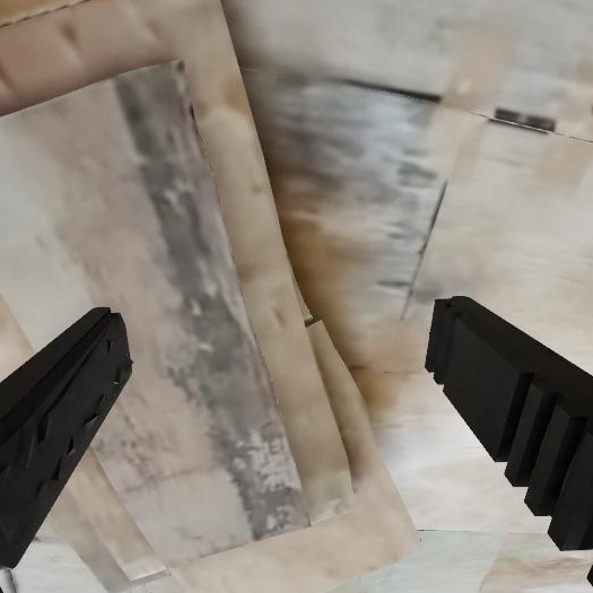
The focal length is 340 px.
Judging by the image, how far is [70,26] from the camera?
0.072 meters

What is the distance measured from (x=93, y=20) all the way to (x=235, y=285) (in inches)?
2.83

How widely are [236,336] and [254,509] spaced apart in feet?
0.228

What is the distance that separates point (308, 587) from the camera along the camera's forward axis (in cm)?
16.0

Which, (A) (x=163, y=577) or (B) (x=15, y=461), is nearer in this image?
(B) (x=15, y=461)

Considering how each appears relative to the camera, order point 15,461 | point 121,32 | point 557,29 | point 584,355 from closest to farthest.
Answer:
point 15,461 → point 121,32 → point 557,29 → point 584,355

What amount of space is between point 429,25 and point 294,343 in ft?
0.323

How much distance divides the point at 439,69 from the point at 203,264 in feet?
0.289

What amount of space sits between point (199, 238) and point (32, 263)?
4.5 centimetres

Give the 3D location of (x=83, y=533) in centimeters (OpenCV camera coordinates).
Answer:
(-8.8, 9.7, 13.8)

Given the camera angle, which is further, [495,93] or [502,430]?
[495,93]

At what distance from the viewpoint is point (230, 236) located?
0.309 feet

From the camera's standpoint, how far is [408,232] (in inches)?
4.69

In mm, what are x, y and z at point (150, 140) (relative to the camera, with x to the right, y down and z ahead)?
(-37, -39, 81)

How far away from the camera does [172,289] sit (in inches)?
3.71

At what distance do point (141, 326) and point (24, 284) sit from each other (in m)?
0.033

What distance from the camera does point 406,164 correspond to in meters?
0.109

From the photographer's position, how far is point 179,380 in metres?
0.104

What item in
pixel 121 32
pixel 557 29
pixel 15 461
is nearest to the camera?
pixel 15 461

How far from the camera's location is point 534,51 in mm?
100

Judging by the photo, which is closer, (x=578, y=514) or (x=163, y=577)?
(x=578, y=514)

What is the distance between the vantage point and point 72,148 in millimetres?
79

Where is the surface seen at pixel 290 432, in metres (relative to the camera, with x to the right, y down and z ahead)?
(-0.003, 0.046, 0.120)
